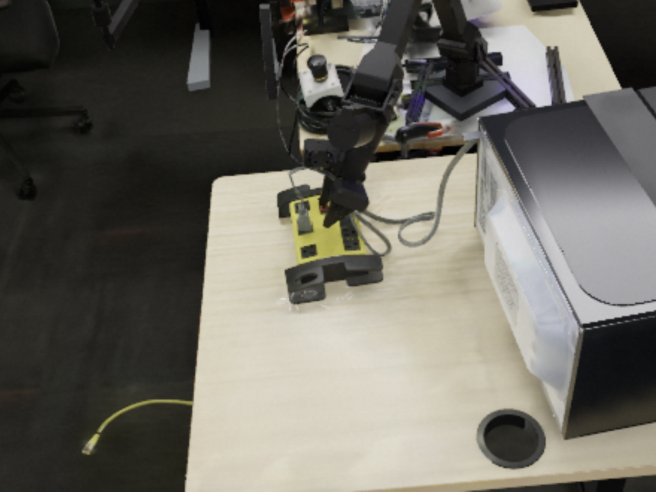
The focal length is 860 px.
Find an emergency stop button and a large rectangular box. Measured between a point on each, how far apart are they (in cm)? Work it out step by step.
Emergency stop button: at (315, 81), depth: about 176.1 cm
Large rectangular box: at (626, 218), depth: about 115.2 cm
Offset in the image plane: about 51.0 cm
Depth offset = 176.1 - 115.2 = 60.9 cm
Straight-line distance = sqrt(offset in the image plane^2 + depth offset^2) = sqrt(51.0^2 + 60.9^2) = 79.4 cm
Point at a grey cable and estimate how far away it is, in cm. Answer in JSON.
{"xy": [374, 216], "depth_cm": 154.5}
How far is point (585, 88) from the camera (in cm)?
183.2
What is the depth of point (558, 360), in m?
1.119
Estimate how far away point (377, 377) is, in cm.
130.7
